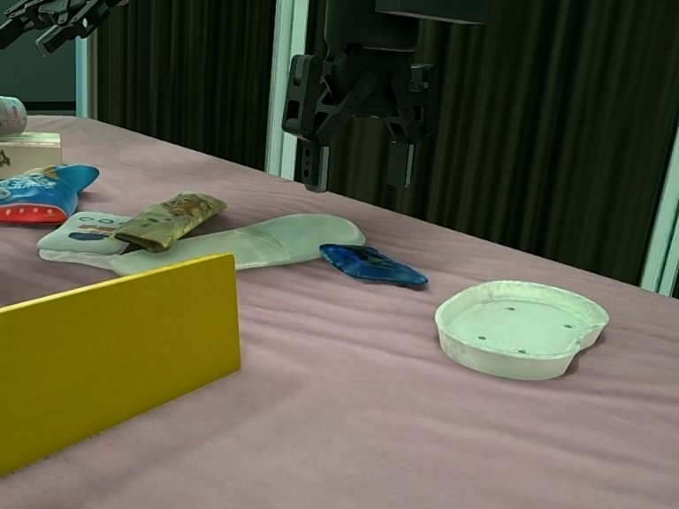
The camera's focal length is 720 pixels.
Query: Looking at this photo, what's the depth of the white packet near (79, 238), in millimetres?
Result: Approx. 652 millimeters.
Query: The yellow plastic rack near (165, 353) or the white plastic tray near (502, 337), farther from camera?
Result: The white plastic tray.
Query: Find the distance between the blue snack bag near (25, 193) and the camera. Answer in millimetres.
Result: Approx. 725 millimeters.
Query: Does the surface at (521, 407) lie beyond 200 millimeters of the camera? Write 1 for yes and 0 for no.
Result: 1
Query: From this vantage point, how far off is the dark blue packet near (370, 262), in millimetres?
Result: Approx. 658 millimeters.
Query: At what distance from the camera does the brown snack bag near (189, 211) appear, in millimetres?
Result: Approx. 719 millimeters.
